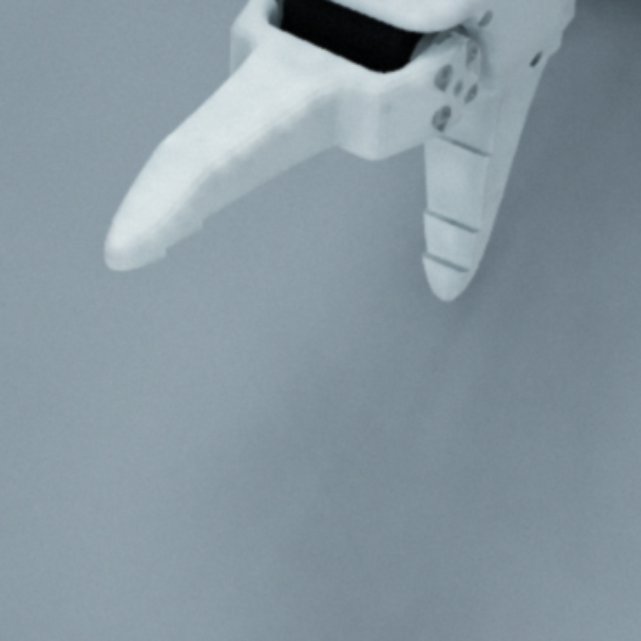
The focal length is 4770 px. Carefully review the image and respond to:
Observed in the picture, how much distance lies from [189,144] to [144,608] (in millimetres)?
179

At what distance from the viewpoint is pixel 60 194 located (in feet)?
3.76

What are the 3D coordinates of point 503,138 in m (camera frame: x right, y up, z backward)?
(0.040, 0.039, -1.032)

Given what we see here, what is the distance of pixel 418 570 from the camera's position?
1080mm

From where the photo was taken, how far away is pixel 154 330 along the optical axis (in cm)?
112.4

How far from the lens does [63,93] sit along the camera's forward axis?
115.6cm

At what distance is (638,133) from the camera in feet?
3.63

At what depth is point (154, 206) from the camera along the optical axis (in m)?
0.94

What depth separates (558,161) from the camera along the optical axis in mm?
1110

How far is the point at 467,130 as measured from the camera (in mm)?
1031

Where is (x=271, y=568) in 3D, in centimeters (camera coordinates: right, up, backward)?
(-1.1, -5.7, -109.1)

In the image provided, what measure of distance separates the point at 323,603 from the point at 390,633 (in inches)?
0.71

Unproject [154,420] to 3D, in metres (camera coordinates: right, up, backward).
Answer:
(-0.039, -0.023, -1.115)

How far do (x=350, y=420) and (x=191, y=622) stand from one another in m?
0.06

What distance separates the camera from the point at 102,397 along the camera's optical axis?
112.1 cm
